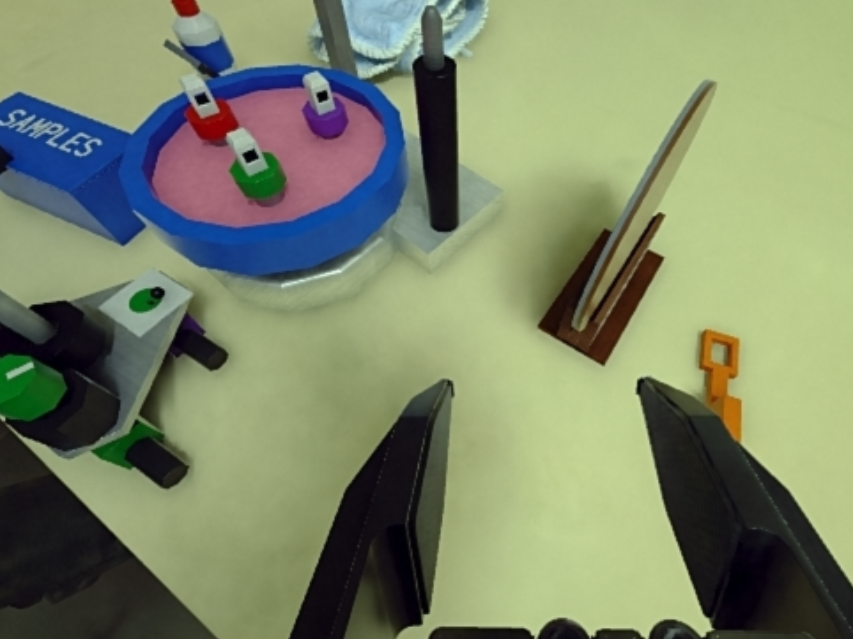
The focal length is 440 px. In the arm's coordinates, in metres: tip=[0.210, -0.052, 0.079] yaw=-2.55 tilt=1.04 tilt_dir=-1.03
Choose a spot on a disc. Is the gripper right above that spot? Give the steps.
Disc: at (627, 220)
Spot straight below the gripper: (504, 489)
Offset right in the image ≈ 0.042 m
Offset up in the image ≈ 0.085 m
Image right, in the arm's axes = (cos(yaw), sin(yaw)) = (cos(-2.55), sin(-2.55)) = (-0.830, -0.558)
Image up, in the arm's axes = (-sin(yaw), cos(yaw)) = (0.558, -0.830)
Move = offset right * image right + offset up * image up = 0.042 * (-0.830, -0.558) + 0.085 * (0.558, -0.830) = (0.013, -0.094) m
Goal = tip + move = (0.210, -0.052) + (0.013, -0.094) = (0.223, -0.146) m
Length of the move = sqrt(0.013^2 + (-0.094)^2) = 0.095 m
Lined up (within 0.02 m)? 0.095 >= 0.02, so no
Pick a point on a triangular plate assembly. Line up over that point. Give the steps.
Triangular plate assembly: at (112, 383)
Spot straight below the gripper: (504, 489)
Offset right in the image ≈ -0.202 m
Offset up in the image ≈ 0.040 m
Image right, in the arm's axes = (cos(yaw), sin(yaw)) = (cos(-2.55), sin(-2.55)) = (-0.830, -0.558)
Image up, in the arm's axes = (-sin(yaw), cos(yaw)) = (0.558, -0.830)
Move = offset right * image right + offset up * image up = -0.202 * (-0.830, -0.558) + 0.040 * (0.558, -0.830) = (0.190, 0.080) m
Goal = tip + move = (0.210, -0.052) + (0.190, 0.080) = (0.400, 0.028) m
Length of the move = sqrt(0.190^2 + 0.080^2) = 0.206 m
Lined up before moving (within 0.02 m)? 0.206 >= 0.02, so no
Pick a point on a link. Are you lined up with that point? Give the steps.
Link: at (721, 374)
Spot straight below the gripper: (504, 489)
Offset right in the image ≈ 0.136 m
Offset up in the image ≈ 0.069 m
Image right, in the arm's axes = (cos(yaw), sin(yaw)) = (cos(-2.55), sin(-2.55)) = (-0.830, -0.558)
Image up, in the arm's axes = (-sin(yaw), cos(yaw)) = (0.558, -0.830)
Move = offset right * image right + offset up * image up = 0.136 * (-0.830, -0.558) + 0.069 * (0.558, -0.830) = (-0.074, -0.133) m
Goal = tip + move = (0.210, -0.052) + (-0.074, -0.133) = (0.136, -0.185) m
Length of the move = sqrt((-0.074)^2 + (-0.133)^2) = 0.152 m
Lined up (within 0.02 m)? 0.152 >= 0.02, so no
